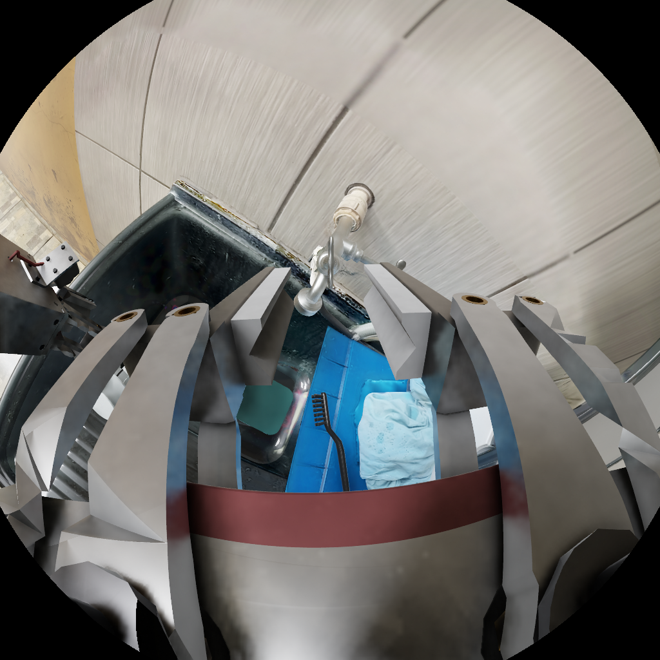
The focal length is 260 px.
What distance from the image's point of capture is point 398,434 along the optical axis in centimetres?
28.1

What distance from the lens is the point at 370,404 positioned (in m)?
0.300

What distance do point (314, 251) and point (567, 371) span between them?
0.264 m

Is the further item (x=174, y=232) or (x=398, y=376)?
(x=174, y=232)

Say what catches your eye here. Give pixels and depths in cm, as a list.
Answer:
- silver wall tap (353, 212): 26.3 cm
- black cleaning brush (326, 423): 29.5 cm

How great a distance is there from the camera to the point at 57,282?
113 millimetres

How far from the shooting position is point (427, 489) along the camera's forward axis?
1.8cm

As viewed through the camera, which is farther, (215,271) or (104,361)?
(215,271)

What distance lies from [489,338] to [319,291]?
0.196 metres

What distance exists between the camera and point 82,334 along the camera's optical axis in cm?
26.9

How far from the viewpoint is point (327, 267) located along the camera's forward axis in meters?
0.175

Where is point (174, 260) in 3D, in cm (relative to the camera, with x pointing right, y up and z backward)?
(-31.5, 14.2, -44.4)

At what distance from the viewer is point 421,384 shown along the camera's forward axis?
0.356 metres

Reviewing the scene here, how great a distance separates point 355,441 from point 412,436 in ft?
0.251

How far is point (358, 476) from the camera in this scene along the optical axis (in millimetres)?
299

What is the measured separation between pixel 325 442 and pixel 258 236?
1.097 ft

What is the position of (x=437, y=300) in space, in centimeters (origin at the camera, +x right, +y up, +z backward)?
(2.8, 0.8, -6.4)

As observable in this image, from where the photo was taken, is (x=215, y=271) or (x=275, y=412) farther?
(x=275, y=412)
